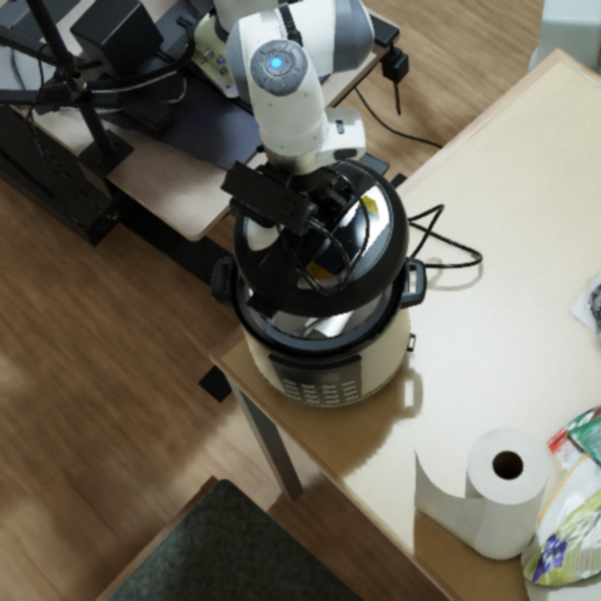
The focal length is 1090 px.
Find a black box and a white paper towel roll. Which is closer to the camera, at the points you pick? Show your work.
Black box: pixel (127, 23), depth ~ 203.3 cm
White paper towel roll: pixel (511, 491), depth ~ 143.2 cm
Depths: 143.2 < 203.3
Answer: white paper towel roll
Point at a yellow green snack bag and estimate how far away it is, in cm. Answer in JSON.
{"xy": [591, 539], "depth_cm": 160.7}
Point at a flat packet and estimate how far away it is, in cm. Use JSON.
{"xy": [560, 447], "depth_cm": 172.8}
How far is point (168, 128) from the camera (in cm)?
205.7
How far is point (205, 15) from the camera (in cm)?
205.4
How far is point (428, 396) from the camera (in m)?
1.806
